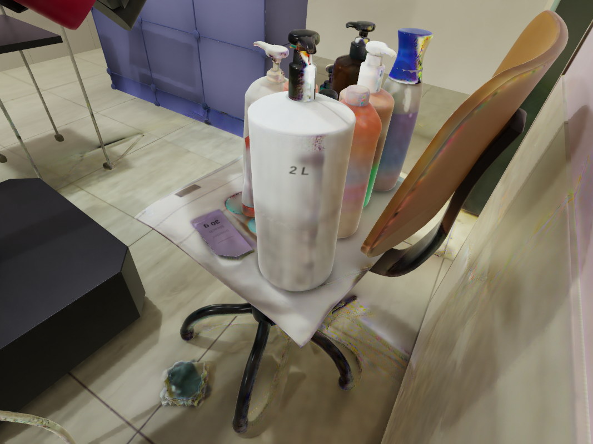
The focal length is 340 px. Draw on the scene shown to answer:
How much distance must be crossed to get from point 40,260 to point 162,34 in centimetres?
140.5

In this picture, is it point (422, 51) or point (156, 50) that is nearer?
point (422, 51)

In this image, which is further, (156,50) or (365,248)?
(156,50)

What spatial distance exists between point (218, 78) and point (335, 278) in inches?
61.51

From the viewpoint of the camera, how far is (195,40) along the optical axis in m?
1.671

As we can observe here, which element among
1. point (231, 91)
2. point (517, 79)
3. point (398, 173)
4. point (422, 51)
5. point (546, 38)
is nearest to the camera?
point (517, 79)

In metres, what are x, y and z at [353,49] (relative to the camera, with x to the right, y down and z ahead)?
(0.088, -0.264, 0.516)

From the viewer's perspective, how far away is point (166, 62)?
6.111 feet

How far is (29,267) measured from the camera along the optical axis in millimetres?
846

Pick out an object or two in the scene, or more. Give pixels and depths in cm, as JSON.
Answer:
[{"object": "orange backed swivel chair", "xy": [435, 180], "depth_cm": 28.5}, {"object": "purple sachet", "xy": [218, 226], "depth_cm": 53.6}, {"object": "large white pump bottle", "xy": [294, 164], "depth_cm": 34.3}]

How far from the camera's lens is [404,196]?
0.887 feet

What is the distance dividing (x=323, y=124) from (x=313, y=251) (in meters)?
0.159

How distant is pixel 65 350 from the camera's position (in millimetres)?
828

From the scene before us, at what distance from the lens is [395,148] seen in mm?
579

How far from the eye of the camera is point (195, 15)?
5.219 ft

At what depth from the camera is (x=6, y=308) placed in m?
0.760

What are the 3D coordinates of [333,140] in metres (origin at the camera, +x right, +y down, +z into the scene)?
(0.037, -0.081, 0.336)

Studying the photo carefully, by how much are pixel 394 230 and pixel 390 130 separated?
0.960 ft
